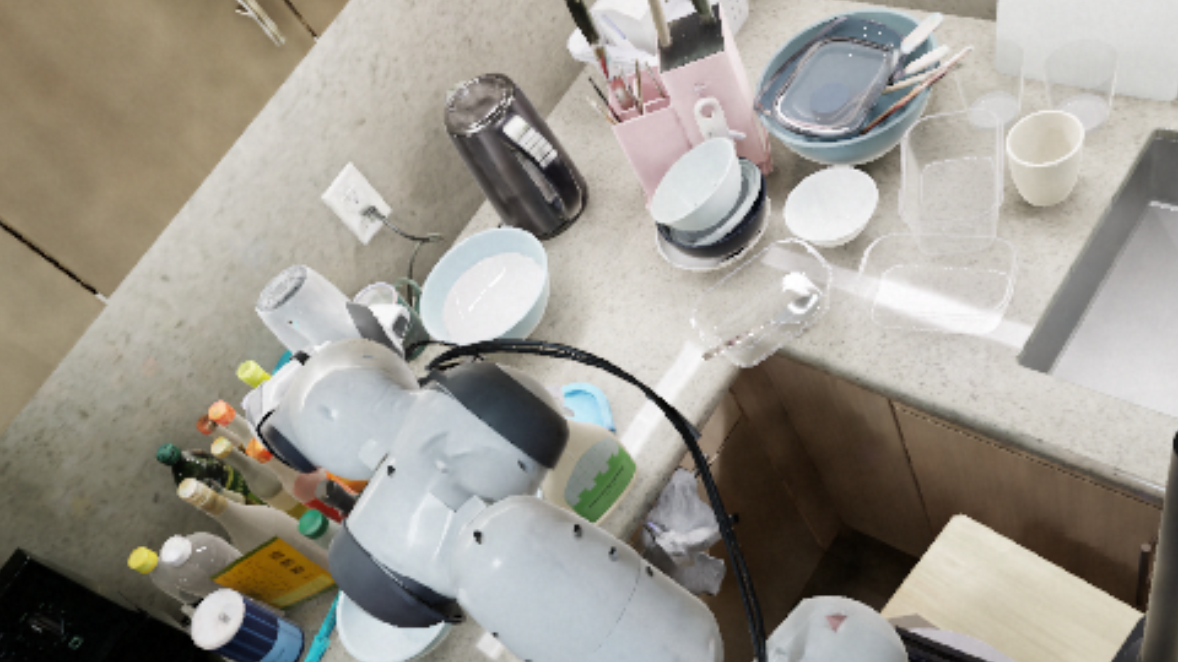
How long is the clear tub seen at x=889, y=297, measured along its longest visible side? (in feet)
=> About 0.7 ft.
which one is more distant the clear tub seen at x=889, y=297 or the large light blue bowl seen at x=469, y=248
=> The large light blue bowl.
